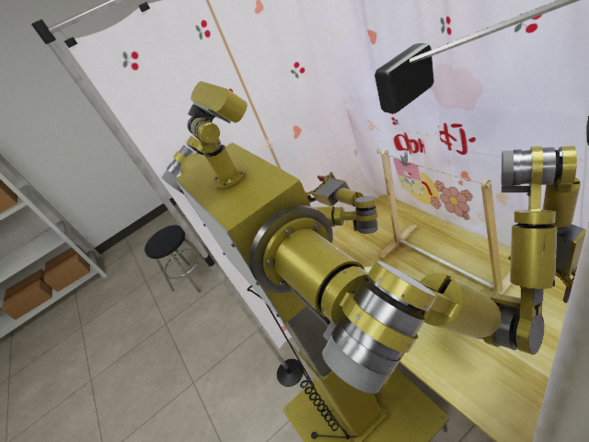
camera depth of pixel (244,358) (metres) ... 2.23
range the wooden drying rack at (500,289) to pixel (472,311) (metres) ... 0.78
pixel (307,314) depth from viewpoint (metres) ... 0.96
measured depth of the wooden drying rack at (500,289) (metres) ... 1.20
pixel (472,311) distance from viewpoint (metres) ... 0.55
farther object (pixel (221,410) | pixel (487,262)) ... pixel (221,410)
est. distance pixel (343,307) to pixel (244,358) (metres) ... 1.91
